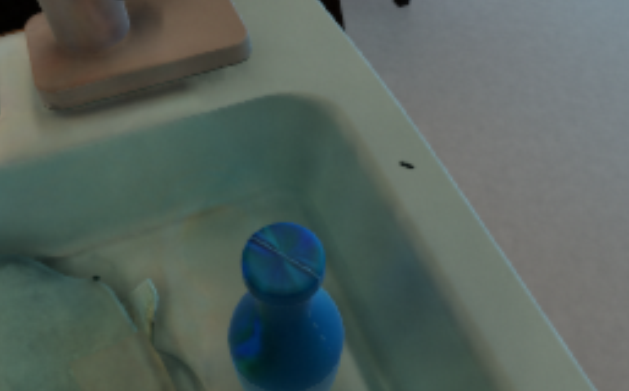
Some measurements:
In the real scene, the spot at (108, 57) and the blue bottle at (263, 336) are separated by 12 centimeters, point to point.
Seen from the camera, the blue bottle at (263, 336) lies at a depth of 13 centimeters.
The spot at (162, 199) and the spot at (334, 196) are 7 centimeters apart.
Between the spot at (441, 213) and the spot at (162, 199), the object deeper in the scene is the spot at (162, 199).
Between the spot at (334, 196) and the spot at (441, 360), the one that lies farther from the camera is the spot at (334, 196).
